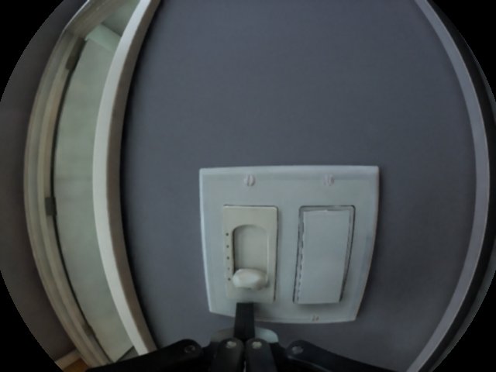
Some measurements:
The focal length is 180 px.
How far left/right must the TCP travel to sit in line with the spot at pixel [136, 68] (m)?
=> 0.116 left
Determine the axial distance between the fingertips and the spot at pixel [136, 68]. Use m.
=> 0.025
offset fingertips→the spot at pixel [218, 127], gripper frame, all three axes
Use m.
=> 0.018 left; 0.128 up; 0.006 forward
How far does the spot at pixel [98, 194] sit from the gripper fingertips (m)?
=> 0.178
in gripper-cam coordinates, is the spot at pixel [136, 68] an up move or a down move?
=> up
